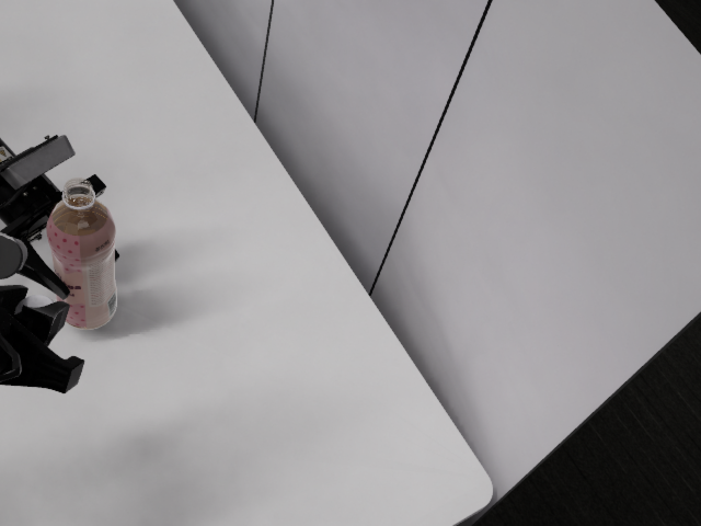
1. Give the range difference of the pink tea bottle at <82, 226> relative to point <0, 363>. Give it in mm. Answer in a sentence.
The pink tea bottle at <82, 226> sits deeper in the scene than point <0, 363>, by 217 millimeters.
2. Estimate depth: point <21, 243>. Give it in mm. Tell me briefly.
The camera is separated from point <21, 243> by 467 millimeters.
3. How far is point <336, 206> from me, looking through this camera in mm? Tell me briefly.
The distance from the camera to point <336, 206> is 1184 millimeters.
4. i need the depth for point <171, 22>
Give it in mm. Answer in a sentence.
Seen from the camera, point <171, 22> lies at a depth of 1254 millimeters.
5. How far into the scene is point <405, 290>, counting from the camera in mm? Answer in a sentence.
The distance between the camera and point <405, 290> comes out to 1051 millimeters.
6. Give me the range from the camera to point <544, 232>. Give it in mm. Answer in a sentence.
In this image, the depth of point <544, 232> is roughly 722 millimeters.
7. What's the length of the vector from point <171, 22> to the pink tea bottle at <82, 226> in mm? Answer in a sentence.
The estimated distance from the pink tea bottle at <82, 226> to point <171, 22> is 664 millimeters.
